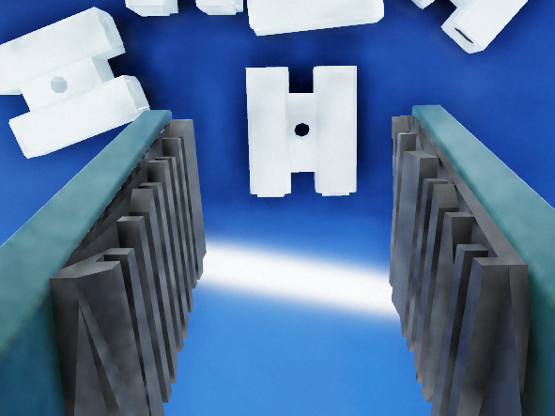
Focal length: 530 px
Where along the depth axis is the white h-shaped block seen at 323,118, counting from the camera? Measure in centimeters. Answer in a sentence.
Looking through the camera, the white h-shaped block seen at 323,118 is about 8.5 cm away.
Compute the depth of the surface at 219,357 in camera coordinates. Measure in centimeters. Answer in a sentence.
The surface at 219,357 lies at roughly 10.3 cm from the camera.
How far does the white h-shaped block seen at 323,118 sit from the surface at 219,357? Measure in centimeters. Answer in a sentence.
The actual distance between the surface at 219,357 and the white h-shaped block seen at 323,118 is close to 5.0 cm.
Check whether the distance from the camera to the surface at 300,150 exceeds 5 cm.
Yes
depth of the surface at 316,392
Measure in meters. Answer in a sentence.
The surface at 316,392 is at a depth of 0.103 m.
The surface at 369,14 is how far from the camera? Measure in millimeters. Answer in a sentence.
From where the picture was taken, the surface at 369,14 is about 82 mm away.
